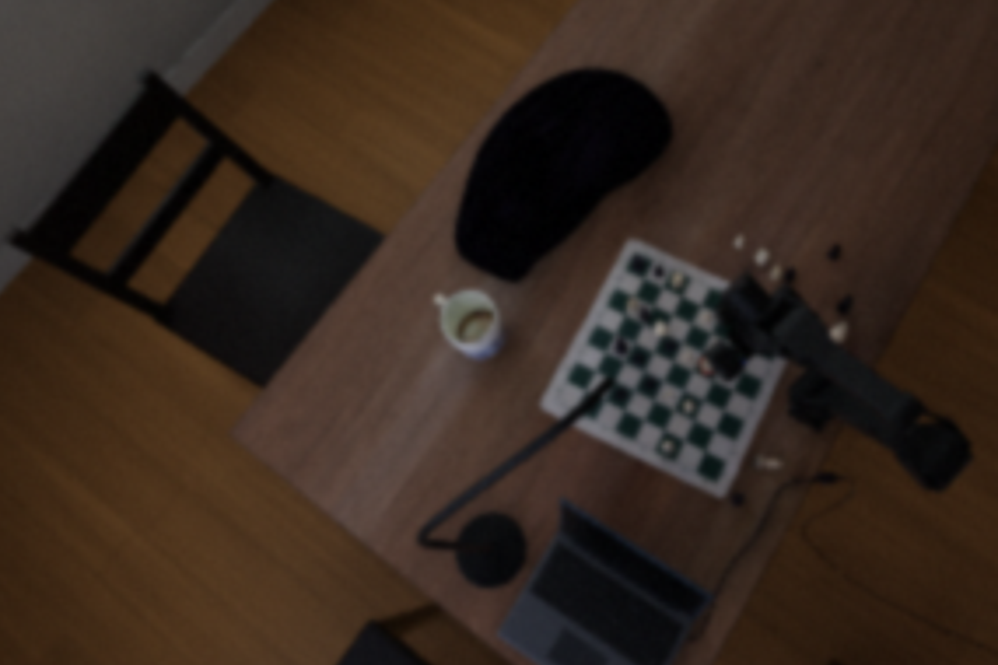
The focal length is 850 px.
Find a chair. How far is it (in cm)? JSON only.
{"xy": [271, 299], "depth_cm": 193.1}
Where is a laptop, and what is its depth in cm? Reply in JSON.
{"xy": [632, 638], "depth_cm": 135.2}
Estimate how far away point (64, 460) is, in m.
2.309
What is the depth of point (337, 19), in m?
2.761
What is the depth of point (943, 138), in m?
1.636
